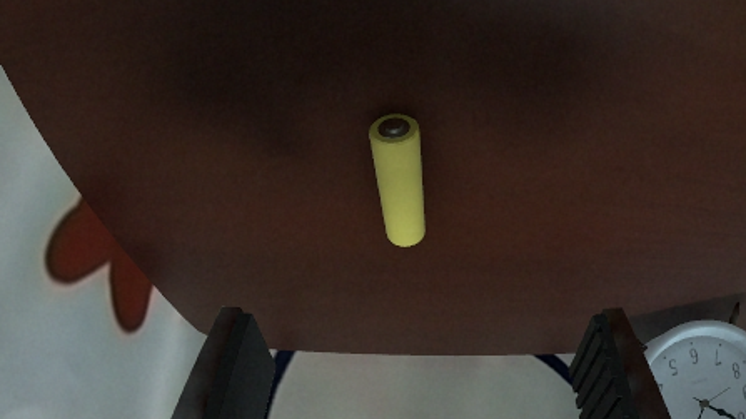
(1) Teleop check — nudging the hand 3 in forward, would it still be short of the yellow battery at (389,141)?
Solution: no
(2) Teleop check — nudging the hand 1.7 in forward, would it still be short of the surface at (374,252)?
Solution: yes
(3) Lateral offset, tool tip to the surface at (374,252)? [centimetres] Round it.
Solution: 2 cm left, more or less.
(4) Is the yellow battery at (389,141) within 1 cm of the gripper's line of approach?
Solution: no
